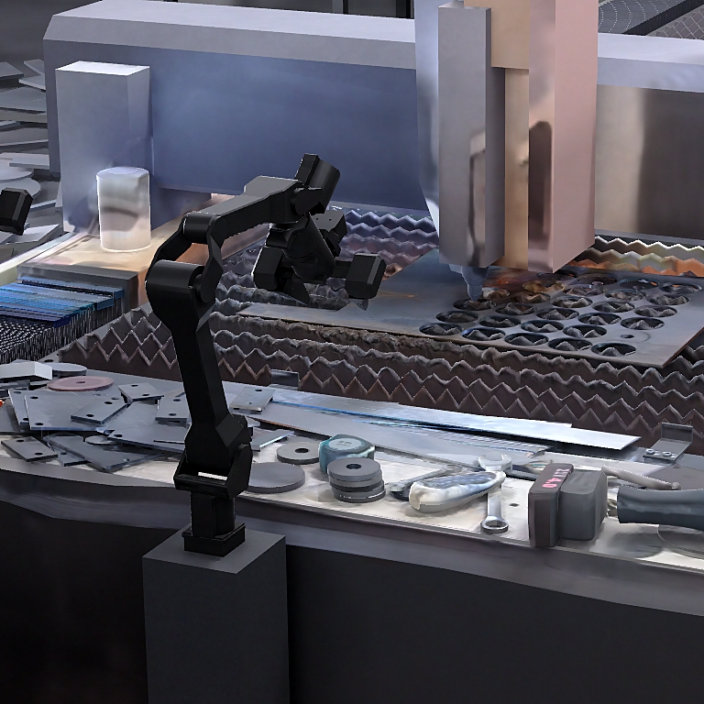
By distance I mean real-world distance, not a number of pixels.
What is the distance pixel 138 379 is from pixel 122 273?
522mm

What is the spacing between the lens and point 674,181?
4.253 m

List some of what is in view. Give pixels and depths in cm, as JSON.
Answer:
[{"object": "large silver wrench", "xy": [495, 510], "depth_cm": 330.1}, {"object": "grey metal ring", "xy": [339, 468], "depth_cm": 337.4}, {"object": "long steel strip", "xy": [551, 431], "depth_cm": 364.5}, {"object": "dark cordless angle grinder", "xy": [665, 501], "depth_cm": 318.2}, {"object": "cut metal sheet", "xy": [407, 290], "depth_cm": 436.0}]

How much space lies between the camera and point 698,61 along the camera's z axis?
423.5 cm

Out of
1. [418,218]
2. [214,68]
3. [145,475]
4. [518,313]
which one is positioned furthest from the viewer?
[418,218]

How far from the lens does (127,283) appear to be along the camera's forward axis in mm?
4407

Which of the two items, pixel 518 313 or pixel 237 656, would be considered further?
pixel 518 313

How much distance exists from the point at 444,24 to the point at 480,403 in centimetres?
67.2

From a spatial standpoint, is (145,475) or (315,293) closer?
(145,475)

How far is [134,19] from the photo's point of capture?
466.9 cm

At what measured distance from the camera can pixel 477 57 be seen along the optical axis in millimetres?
4098

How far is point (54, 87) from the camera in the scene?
15.514 feet

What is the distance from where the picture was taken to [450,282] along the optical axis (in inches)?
173.25

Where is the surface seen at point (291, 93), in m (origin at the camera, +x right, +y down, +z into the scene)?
(-0.111, -0.480, 4.515)

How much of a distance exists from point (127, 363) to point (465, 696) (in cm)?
106.0

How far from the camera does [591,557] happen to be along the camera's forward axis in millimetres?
3180

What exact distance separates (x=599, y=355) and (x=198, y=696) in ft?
3.539

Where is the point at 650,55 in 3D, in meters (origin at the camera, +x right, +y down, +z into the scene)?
(0.527, -0.523, 4.295)
